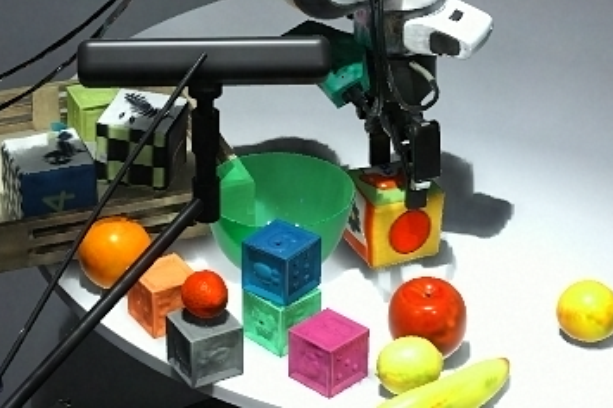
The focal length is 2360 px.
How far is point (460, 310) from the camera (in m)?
2.183
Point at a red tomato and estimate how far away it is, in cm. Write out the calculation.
Position in the image: (430, 320)
Edges: (390, 300), (467, 326)
Size in pixels = sqrt((467 - 390)**2 + (326 - 300)**2) = 81 px
Real size ~ 7.6 cm
Distance from the camera = focal length * real size / size in pixels = 2360 * 7.6 / 81 = 221.4 cm
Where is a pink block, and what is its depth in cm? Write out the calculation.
Position in the image: (316, 363)
Edges: (328, 307), (328, 399)
Size in pixels = 399 - 307 = 92 px
Real size ~ 8.9 cm
Distance from the camera = focal length * real size / size in pixels = 2360 * 8.9 / 92 = 228.3 cm
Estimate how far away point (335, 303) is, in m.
2.302
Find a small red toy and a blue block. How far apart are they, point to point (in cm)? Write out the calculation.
Small red toy: at (202, 299), depth ~ 215.1 cm
Blue block: at (294, 274), depth ~ 219.1 cm
Difference in the image plane ~ 8.5 cm
Depth difference = 219.1 - 215.1 = 4.0 cm
Total distance = sqrt(difference in the image plane**2 + depth difference**2) = sqrt(8.5**2 + 4.0**2) = 9.4 cm
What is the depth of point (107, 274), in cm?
228.2
